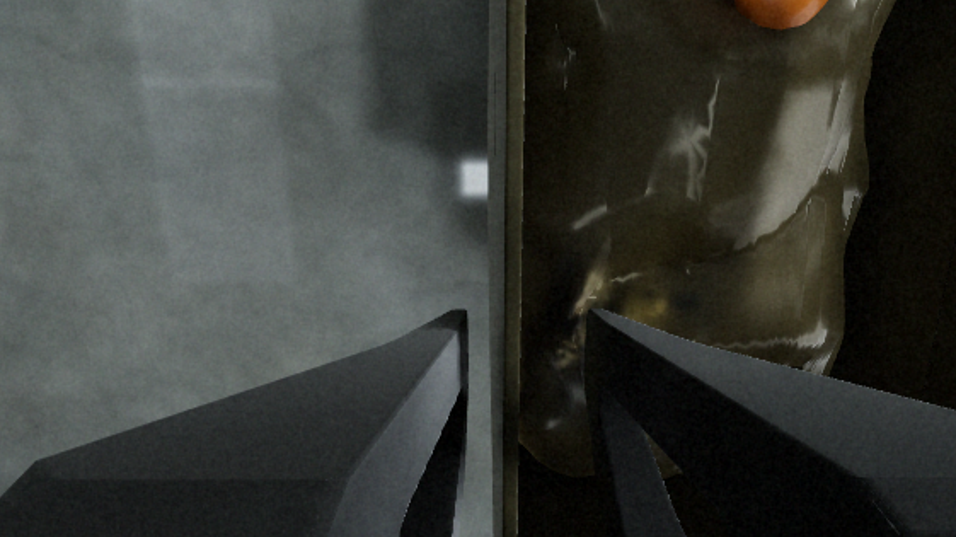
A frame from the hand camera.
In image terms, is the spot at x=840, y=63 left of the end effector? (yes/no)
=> no
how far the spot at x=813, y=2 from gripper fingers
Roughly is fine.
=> 9 cm
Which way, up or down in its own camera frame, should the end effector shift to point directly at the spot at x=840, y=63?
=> up
